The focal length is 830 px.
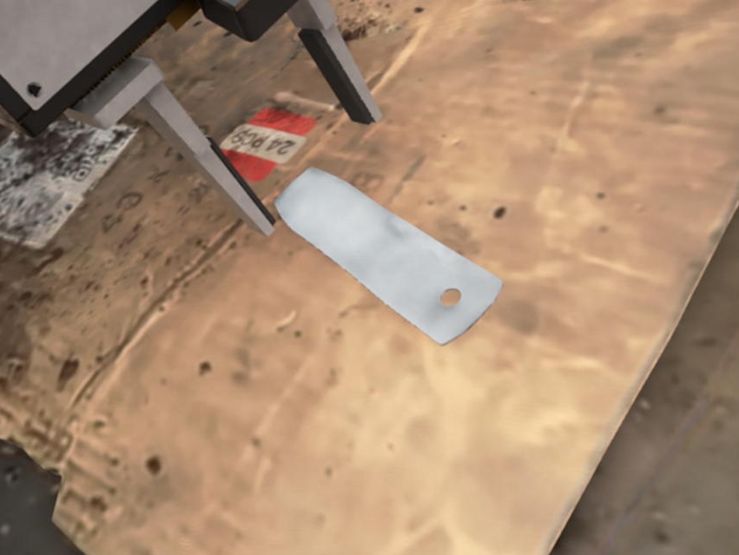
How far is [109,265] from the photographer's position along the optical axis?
38.2cm

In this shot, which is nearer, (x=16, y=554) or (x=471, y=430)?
(x=471, y=430)

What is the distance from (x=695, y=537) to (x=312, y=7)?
0.22 meters

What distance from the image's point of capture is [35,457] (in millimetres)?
331

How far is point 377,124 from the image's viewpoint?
1.271 feet

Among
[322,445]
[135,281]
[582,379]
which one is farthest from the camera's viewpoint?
[135,281]

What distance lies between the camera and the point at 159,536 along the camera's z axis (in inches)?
11.57

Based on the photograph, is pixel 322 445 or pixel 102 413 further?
pixel 102 413

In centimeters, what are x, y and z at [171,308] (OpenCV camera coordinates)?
(-8.3, 1.3, 34.8)

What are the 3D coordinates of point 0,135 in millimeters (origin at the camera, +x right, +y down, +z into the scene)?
(-217, -84, 487)

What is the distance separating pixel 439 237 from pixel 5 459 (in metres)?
0.20

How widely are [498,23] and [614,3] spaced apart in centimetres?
5.4

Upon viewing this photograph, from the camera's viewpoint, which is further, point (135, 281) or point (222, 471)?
point (135, 281)

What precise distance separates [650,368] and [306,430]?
119 millimetres

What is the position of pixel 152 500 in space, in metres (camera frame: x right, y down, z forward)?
(-0.080, 0.082, 0.303)

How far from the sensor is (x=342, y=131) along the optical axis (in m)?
0.39

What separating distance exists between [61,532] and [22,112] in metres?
0.17

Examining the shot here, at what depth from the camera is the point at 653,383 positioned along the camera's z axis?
0.944ft

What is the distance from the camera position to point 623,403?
260 mm

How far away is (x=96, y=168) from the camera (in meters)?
0.44

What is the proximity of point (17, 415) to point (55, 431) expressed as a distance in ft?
0.09

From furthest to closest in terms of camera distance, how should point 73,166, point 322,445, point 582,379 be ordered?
point 73,166, point 322,445, point 582,379

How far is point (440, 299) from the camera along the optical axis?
0.31 m
